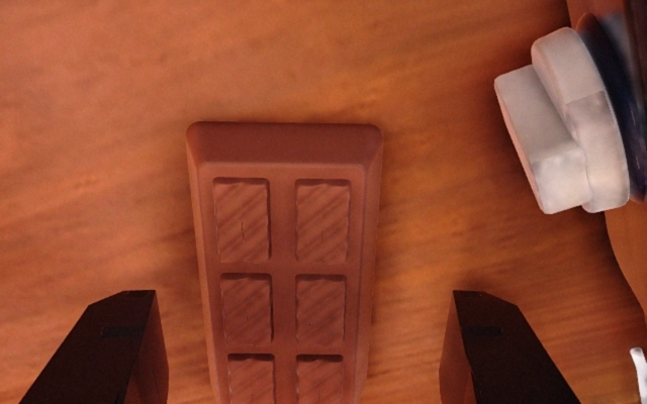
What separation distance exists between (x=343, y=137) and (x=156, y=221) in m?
0.042

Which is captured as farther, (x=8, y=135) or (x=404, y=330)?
(x=404, y=330)

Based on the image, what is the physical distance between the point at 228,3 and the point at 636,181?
66mm

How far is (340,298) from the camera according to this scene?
0.435ft

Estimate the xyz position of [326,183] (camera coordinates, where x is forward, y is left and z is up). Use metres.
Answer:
(0.120, 0.000, 0.003)

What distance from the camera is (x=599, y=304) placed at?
151 mm

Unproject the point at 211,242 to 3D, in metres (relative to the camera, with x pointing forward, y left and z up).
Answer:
(0.128, 0.020, -0.007)

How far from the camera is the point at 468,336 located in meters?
0.118

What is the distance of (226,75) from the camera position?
0.122 m

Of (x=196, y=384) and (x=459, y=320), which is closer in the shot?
(x=459, y=320)

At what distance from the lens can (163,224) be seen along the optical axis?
0.457 feet

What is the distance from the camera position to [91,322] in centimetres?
12.1

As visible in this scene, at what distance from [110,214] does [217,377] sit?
39mm

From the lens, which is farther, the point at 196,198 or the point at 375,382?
the point at 375,382

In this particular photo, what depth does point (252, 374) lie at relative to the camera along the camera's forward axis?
14.4cm

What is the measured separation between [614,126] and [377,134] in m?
0.045

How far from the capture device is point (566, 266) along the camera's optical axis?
14.5 cm
